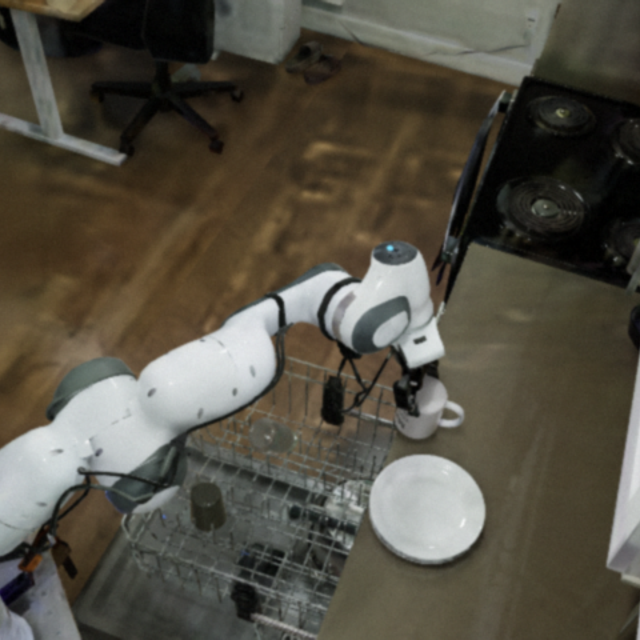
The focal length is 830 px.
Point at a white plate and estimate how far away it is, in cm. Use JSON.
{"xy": [434, 520], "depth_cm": 142.8}
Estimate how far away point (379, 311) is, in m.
1.228
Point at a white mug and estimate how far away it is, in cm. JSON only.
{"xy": [438, 400], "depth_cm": 148.5}
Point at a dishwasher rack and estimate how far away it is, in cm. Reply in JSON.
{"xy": [299, 512], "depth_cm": 178.7}
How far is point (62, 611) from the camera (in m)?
1.469
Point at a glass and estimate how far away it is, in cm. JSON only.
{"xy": [215, 512], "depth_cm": 170.4}
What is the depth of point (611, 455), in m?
1.583
